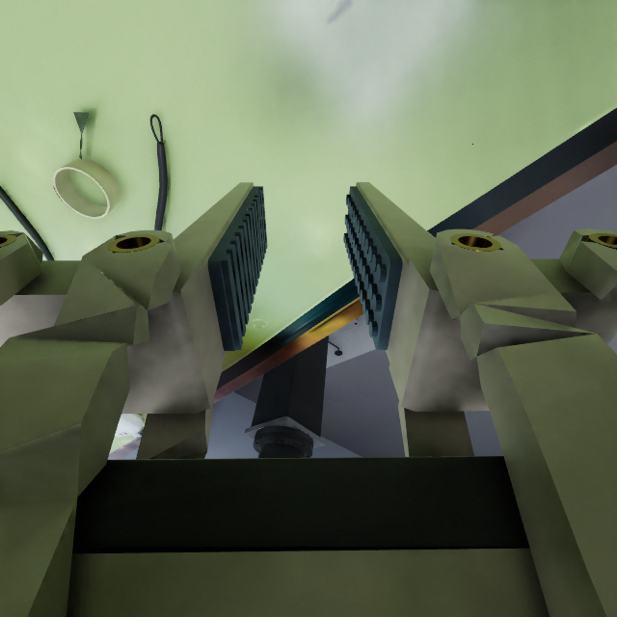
[INFO] depth at the spot at (319, 388): 0.807 m
[INFO] depth at the spot at (334, 611): 0.014 m
[INFO] depth at the black looped cord near (161, 164): 0.242 m
[INFO] depth at the spot at (283, 539): 0.017 m
[INFO] depth at the spot at (213, 339): 0.053 m
[INFO] depth at the spot at (119, 382): 0.023 m
